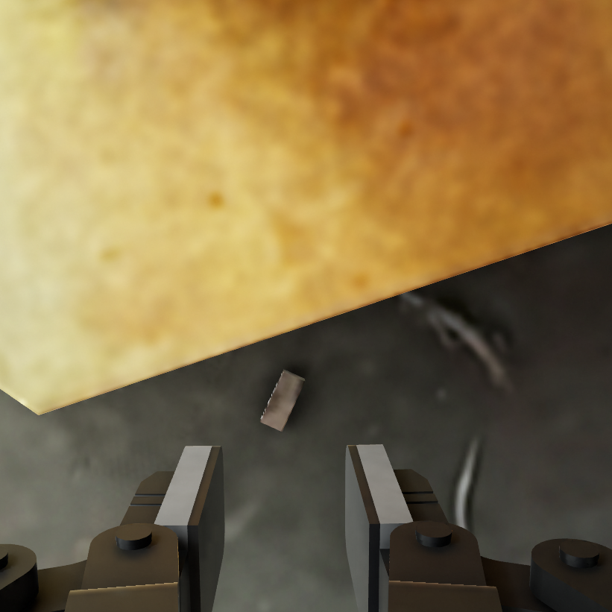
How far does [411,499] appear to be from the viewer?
0.141 m

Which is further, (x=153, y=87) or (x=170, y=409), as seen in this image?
(x=170, y=409)

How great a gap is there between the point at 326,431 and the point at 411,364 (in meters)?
0.028

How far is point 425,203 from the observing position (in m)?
0.160

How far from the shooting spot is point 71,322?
6.31 inches

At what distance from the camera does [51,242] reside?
6.29 inches

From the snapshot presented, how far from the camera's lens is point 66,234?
16.0cm

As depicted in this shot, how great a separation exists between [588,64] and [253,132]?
6.5 cm

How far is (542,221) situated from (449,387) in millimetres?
64

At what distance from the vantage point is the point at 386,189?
0.526 ft

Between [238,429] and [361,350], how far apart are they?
0.122 feet

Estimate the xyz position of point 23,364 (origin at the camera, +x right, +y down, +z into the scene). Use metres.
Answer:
(-0.055, 0.011, 0.160)

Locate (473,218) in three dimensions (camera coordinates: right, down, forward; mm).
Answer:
(32, -17, 161)

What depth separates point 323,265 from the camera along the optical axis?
16.1 cm

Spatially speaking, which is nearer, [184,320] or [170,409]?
[184,320]

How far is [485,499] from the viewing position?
0.698ft
